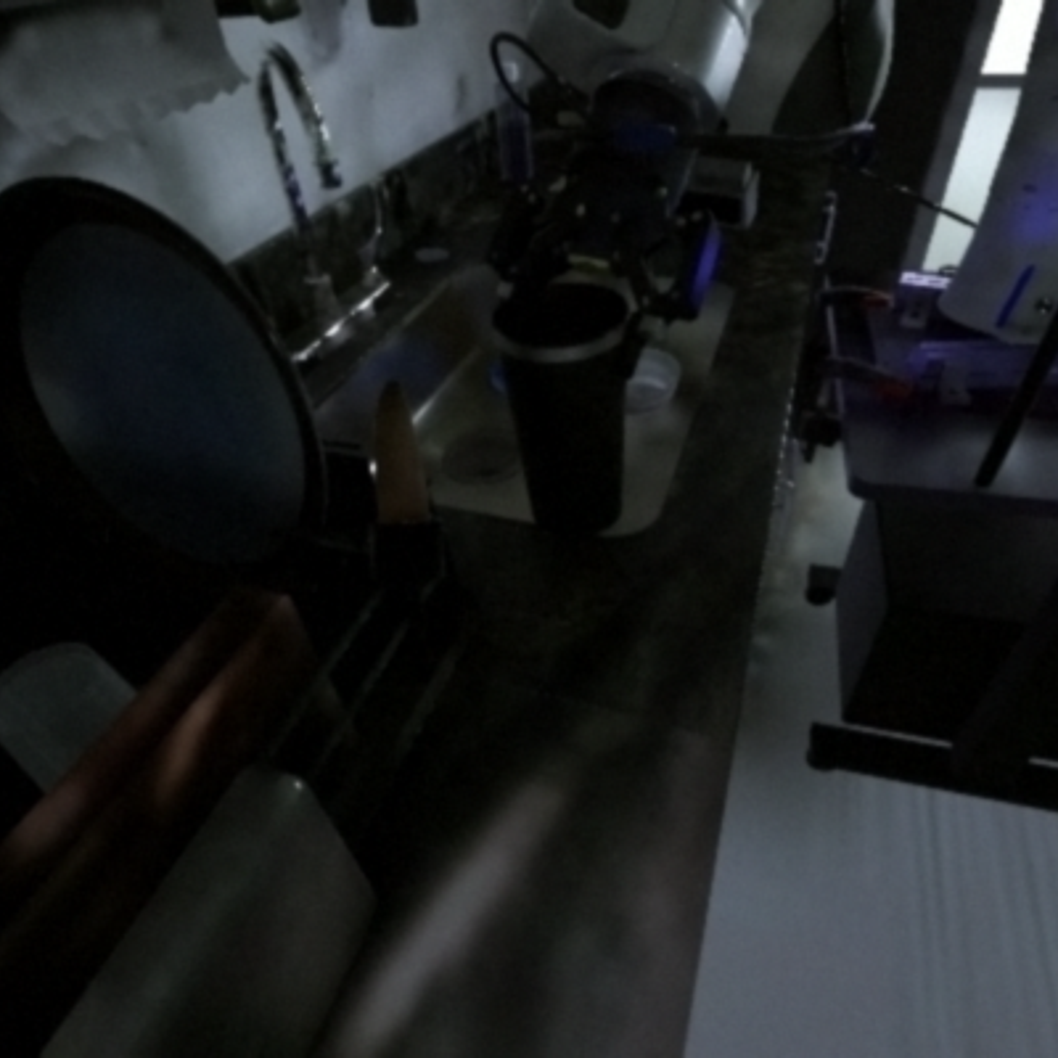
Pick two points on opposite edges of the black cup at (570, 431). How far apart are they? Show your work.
Actual size ≈ 7.3 cm
Edge pixels: (516, 436), (624, 427)
Apparent size = √((624 − 516)² + (436 − 427)²) = 108 px
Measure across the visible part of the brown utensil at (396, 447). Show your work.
Actual size ≈ 7.5 cm
Edge pixels: (389, 381), (405, 523)
Apparent size = √((405 − 389)² + (523 − 381)²) = 143 px
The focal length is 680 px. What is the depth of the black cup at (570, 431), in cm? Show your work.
Depth = focal length × actual size ÷ apparent size = 680 × 7.3 ÷ 108 = 46.0 cm
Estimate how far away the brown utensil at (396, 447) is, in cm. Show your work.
Depth = focal length × actual size ÷ apparent size = 680 × 7.5 ÷ 143 = 35.7 cm
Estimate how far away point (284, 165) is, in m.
0.70
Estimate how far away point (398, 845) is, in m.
0.37
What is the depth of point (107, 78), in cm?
44.3
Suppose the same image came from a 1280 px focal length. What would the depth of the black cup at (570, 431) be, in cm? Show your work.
Depth = focal length × actual size ÷ apparent size = 1280 × 7.3 ÷ 108 = 86.5 cm
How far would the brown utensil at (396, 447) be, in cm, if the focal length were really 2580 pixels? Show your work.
Depth = focal length × actual size ÷ apparent size = 2580 × 7.5 ÷ 143 = 135.3 cm
